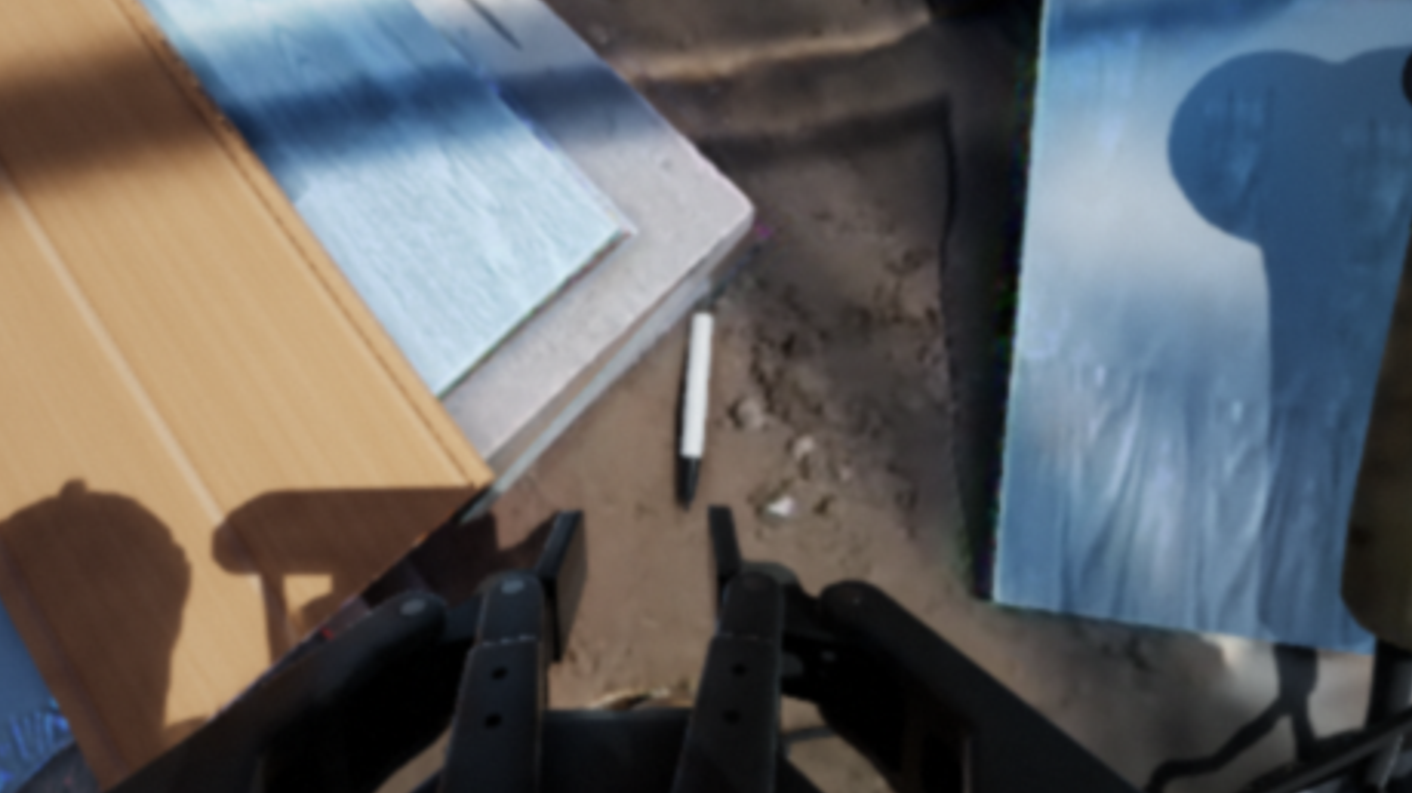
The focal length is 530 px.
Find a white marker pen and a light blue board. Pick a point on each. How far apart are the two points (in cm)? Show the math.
White marker pen: at (693, 456), depth ≈ 29.0 cm
Light blue board: at (398, 195), depth ≈ 24.6 cm
Gap across the image ≈ 19.0 cm
Depth gap = 29.0 − 24.6 = 4.4 cm
Straight-line distance = √(gap across the image² + depth gap²) = √(19.0² + 4.4²) = 19.5 cm
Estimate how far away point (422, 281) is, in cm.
24.1
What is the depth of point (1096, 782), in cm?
6.7
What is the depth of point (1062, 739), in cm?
7.3
